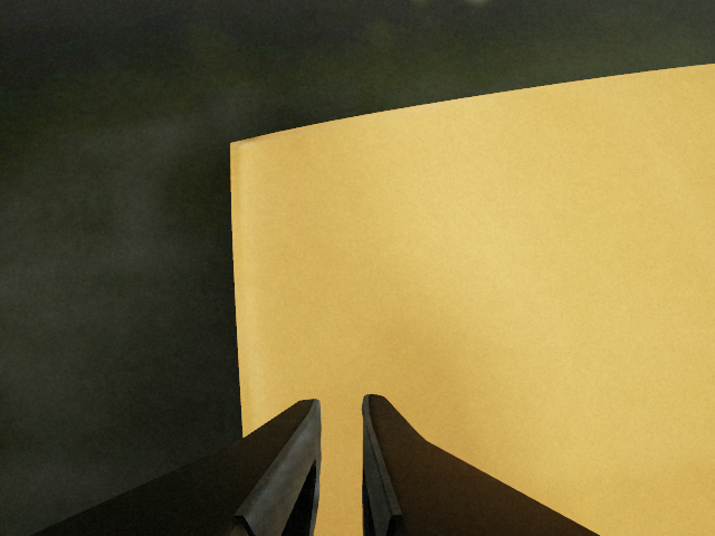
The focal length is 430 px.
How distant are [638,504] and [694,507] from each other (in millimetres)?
11

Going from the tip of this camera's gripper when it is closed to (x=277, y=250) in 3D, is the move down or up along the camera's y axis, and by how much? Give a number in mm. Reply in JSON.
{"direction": "up", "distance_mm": 41}

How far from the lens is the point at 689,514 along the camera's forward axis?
0.302ft

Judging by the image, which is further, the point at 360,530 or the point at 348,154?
the point at 348,154

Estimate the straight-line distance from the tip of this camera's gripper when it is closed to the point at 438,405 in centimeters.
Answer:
2.5

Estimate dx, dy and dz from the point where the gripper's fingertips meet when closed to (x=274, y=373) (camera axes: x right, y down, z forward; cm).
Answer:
(-1.9, -0.6, 1.8)

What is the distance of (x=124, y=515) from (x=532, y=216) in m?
0.12

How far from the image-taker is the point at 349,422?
4.35 inches

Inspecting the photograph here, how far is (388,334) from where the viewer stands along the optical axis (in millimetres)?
118

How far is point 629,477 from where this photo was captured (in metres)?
0.10

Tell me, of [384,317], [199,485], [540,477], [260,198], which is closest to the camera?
[199,485]

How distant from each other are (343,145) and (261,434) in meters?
0.11

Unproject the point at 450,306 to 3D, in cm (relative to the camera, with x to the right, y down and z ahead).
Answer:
(2.6, 1.1, 11.9)

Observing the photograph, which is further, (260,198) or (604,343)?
(260,198)

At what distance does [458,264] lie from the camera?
12.4 centimetres

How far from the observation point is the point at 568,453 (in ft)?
0.33

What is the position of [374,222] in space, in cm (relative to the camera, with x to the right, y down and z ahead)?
(0.5, -1.4, 13.3)

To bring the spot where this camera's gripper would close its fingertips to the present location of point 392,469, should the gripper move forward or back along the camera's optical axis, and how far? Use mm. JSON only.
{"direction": "back", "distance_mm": 48}

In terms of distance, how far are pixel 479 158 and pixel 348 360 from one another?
79 millimetres

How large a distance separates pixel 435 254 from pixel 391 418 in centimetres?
5.9

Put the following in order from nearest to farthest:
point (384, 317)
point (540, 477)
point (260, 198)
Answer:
point (540, 477) < point (384, 317) < point (260, 198)

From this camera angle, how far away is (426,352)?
0.11 m

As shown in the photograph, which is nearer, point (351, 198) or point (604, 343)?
point (604, 343)

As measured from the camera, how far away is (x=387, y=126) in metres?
0.15

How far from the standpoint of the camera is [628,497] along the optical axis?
95mm

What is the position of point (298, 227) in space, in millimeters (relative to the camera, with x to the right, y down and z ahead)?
(-19, -13, 135)

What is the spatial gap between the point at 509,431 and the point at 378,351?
0.04 m
